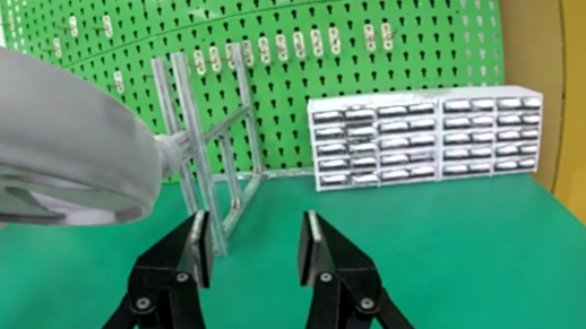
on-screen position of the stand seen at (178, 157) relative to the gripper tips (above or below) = above
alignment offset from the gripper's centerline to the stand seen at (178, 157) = 11.3cm left, then 9.2cm down
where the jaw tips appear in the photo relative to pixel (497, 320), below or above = above
